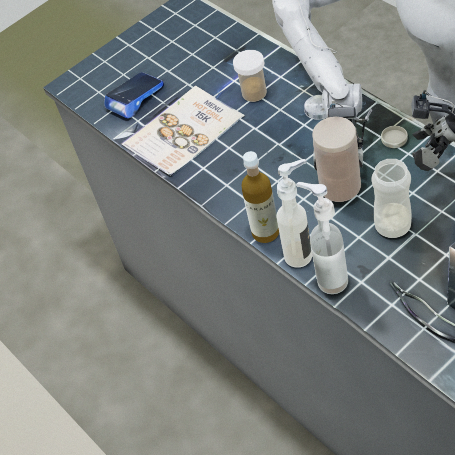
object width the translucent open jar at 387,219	8 centimetres.
